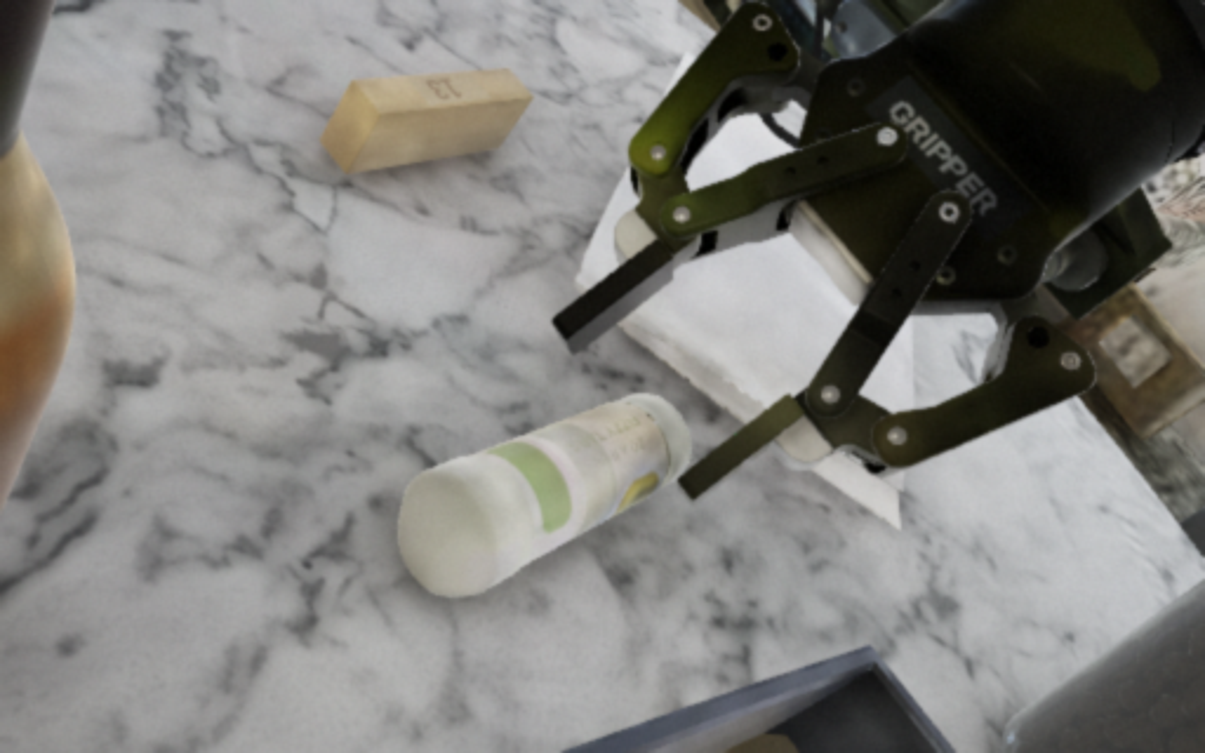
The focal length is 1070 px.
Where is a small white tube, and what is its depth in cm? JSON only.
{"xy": [455, 544], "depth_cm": 23.6}
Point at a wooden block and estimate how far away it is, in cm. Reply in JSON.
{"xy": [394, 135], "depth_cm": 32.5}
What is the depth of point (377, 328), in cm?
29.3
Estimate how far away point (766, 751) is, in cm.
14.9
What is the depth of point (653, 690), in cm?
27.0
